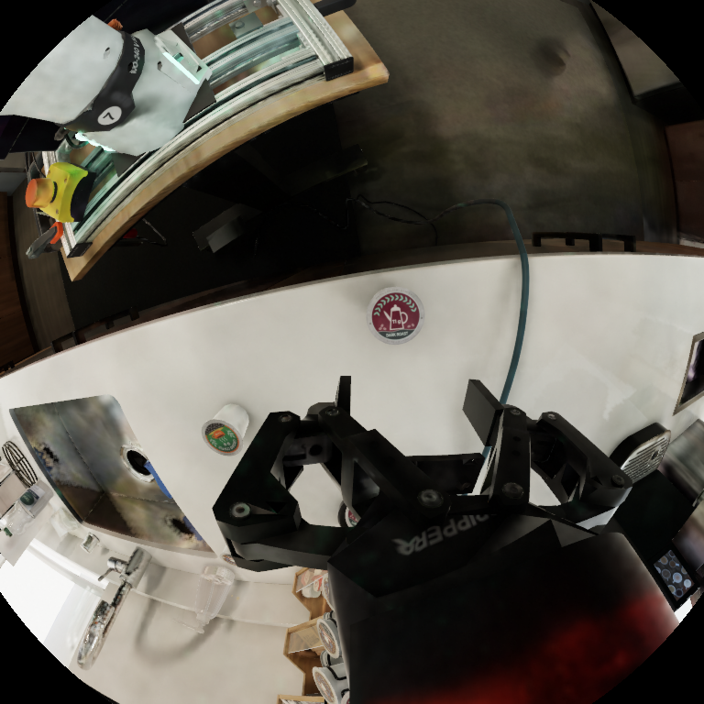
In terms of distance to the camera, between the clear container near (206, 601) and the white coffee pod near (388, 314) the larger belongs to the clear container.
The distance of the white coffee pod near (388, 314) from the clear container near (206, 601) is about 0.645m.
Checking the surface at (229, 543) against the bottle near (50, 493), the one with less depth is the surface at (229, 543).
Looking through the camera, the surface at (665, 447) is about 0.336m away.
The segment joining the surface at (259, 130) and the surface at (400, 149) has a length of 0.858m.
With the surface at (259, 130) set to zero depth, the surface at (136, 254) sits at 0.755m.
